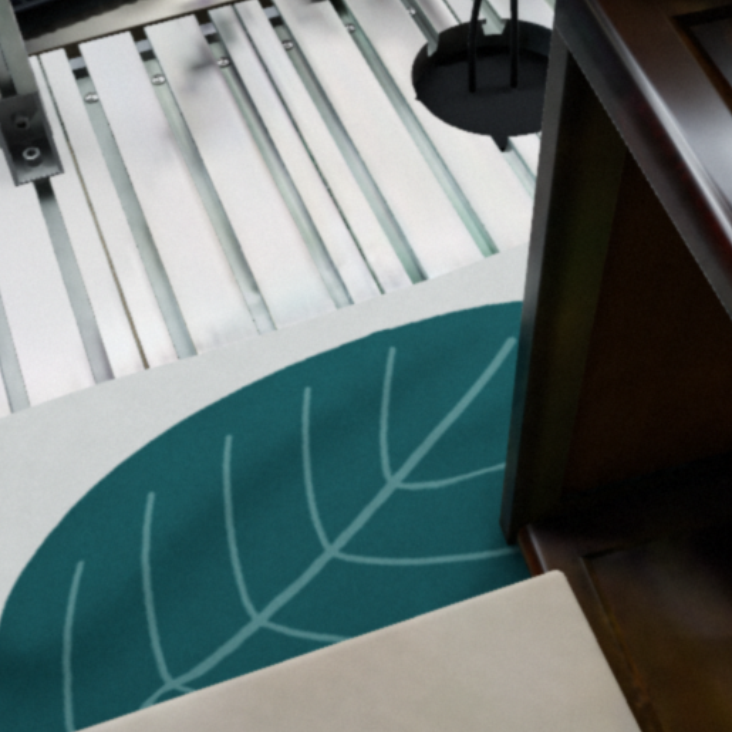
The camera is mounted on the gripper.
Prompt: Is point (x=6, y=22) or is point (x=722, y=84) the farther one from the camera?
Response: Point (x=6, y=22)

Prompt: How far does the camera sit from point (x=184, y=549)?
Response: 47.2 centimeters

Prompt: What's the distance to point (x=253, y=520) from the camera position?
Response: 48.3 centimeters

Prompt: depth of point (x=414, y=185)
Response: 60.1 centimeters

